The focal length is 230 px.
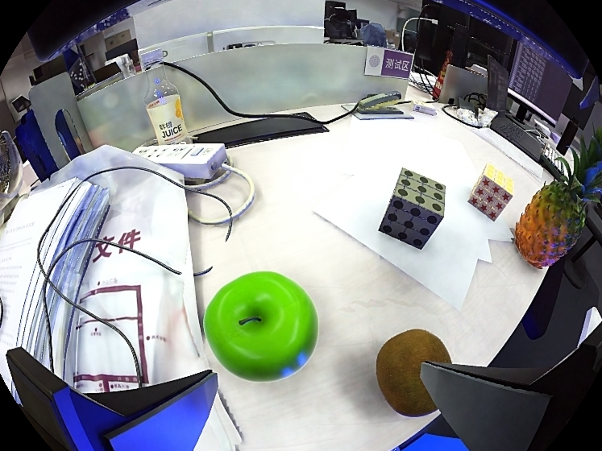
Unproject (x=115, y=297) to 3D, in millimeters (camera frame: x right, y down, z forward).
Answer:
(-174, 68, 159)

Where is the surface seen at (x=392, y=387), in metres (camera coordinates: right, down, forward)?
(0.062, 0.109, 0.119)

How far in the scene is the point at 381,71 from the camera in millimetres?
502

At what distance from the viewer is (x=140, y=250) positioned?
200 mm

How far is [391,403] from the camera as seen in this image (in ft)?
0.396

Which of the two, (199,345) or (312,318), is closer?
(312,318)

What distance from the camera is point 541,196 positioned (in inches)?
7.33

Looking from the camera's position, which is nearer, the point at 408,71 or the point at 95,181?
the point at 95,181

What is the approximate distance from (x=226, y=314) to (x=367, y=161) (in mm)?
313

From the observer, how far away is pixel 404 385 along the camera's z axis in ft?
0.371

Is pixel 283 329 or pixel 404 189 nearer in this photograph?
pixel 283 329

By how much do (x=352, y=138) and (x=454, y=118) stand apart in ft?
1.504

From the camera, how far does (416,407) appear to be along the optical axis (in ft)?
0.344

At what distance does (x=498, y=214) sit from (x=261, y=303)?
13.91 inches

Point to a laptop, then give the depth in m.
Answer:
(495, 73), 0.489 m

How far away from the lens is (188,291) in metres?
0.192

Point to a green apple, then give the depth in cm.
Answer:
(270, 330), 12.2 cm

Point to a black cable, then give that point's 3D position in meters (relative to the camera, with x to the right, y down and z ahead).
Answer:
(336,118), at (0.077, -0.231, 0.457)

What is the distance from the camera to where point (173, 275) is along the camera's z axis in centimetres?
19.6

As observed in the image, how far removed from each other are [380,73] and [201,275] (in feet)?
2.082
